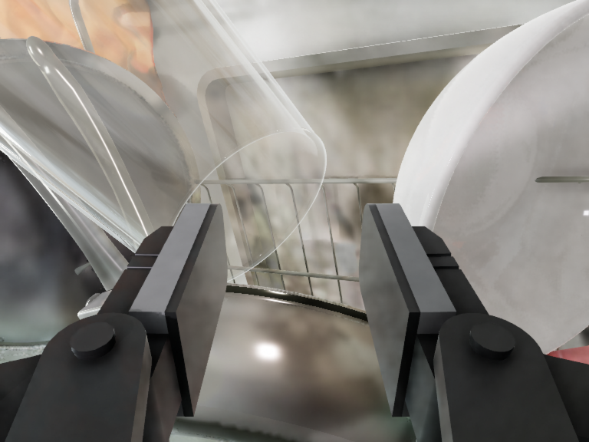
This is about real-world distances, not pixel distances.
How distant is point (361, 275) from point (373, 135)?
0.210 metres

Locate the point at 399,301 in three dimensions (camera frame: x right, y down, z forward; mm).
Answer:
(16, 12, 65)

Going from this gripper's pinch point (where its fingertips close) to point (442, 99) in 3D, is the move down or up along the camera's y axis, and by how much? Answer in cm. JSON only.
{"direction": "up", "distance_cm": 4.9}

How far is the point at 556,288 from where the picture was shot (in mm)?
221

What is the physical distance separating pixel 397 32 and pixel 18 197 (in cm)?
25.2

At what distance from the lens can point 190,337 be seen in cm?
6.8

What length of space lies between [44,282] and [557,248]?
0.303 metres

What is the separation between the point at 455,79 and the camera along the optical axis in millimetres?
150

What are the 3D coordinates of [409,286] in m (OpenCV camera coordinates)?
(0.017, 0.010, 0.065)

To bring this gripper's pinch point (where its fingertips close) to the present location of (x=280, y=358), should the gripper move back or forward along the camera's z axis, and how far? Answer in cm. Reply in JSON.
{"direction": "forward", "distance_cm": 10.5}

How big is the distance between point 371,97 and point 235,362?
0.183m

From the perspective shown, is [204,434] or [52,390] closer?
[52,390]

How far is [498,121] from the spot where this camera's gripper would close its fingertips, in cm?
15.1

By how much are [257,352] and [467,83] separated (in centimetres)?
14.1

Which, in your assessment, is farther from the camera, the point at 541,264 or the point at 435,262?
the point at 541,264

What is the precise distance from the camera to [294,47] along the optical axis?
0.980ft

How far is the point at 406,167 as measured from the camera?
0.156 meters

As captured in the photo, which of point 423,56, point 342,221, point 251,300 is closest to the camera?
point 251,300

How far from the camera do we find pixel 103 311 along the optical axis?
0.216 feet

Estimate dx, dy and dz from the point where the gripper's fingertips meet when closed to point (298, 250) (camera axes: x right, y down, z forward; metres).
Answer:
(0.004, 0.018, 0.274)

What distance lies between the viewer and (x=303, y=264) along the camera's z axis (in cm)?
37.1

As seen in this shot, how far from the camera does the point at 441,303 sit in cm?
6.1

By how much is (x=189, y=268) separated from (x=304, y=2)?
0.858ft

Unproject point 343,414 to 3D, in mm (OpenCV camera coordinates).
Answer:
(22, 89, 199)

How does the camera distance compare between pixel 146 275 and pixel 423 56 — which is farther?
pixel 423 56

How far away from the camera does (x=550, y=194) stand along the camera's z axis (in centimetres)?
22.7

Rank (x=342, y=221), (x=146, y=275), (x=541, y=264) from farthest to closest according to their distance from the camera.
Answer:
(x=342, y=221) → (x=541, y=264) → (x=146, y=275)
